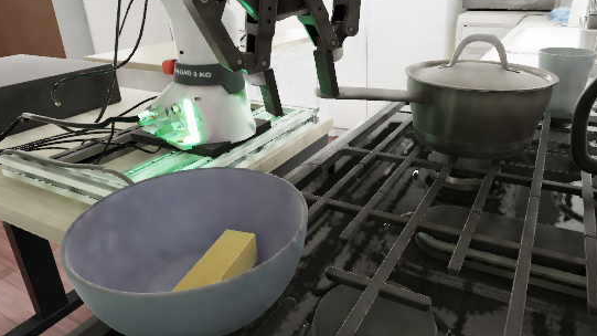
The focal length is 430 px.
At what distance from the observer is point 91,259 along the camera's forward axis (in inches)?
13.03

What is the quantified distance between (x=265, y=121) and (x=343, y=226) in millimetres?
393

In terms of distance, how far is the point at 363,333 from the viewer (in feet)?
1.124

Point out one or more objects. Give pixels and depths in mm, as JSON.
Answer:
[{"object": "blue bowl", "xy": [119, 230], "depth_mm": 364}, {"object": "pot", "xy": [450, 134], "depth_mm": 533}, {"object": "stove grate", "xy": [359, 132], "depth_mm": 660}]

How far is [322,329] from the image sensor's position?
1.148 feet

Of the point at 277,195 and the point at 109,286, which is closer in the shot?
the point at 109,286

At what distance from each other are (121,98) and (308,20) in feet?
3.512

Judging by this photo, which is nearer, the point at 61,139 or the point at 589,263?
the point at 589,263

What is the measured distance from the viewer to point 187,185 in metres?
0.397

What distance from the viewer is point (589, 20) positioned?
97.5 cm

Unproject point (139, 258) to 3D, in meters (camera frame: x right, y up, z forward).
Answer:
(-0.132, -0.074, 0.368)

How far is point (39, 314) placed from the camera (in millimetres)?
1576

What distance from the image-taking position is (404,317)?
0.354 meters

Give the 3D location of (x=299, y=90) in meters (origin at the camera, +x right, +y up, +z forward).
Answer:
(0.008, 0.376, 2.046)

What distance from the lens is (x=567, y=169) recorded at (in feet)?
2.112

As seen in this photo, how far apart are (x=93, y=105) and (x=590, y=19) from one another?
1261 millimetres

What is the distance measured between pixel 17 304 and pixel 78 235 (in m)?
1.808

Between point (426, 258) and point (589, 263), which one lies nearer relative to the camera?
point (589, 263)
